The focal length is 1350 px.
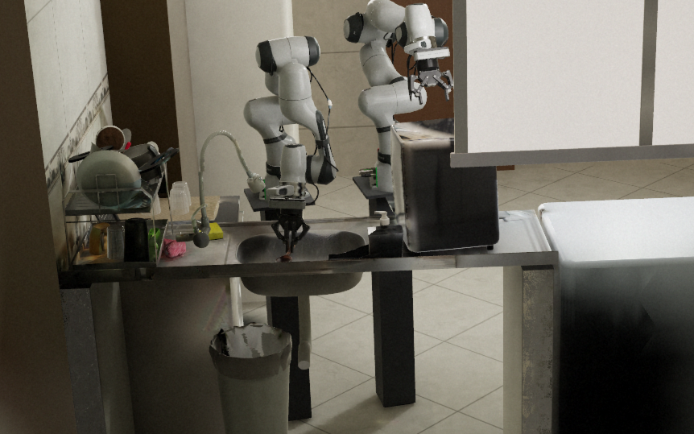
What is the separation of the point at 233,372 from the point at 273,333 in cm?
26.8

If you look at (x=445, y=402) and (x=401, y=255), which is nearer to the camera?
(x=401, y=255)

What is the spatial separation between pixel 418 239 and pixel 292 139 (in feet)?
2.500

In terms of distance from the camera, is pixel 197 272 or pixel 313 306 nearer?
pixel 197 272

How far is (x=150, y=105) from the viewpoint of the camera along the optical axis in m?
5.303

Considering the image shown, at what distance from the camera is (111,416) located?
4513 millimetres

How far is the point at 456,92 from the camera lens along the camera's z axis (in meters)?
4.027

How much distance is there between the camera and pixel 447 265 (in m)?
4.225

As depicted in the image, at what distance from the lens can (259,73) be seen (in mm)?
5940

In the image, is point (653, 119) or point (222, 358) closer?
point (653, 119)

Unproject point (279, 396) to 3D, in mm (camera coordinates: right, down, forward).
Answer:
(-237, 633, 4750)

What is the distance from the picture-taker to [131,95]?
528.7cm

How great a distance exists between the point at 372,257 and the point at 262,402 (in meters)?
0.807

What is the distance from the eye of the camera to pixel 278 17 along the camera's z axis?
19.211ft

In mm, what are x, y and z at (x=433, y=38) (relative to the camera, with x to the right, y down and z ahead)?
(294, -606, 4581)

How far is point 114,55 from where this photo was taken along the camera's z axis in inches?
205.97

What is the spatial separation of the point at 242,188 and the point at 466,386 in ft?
4.689

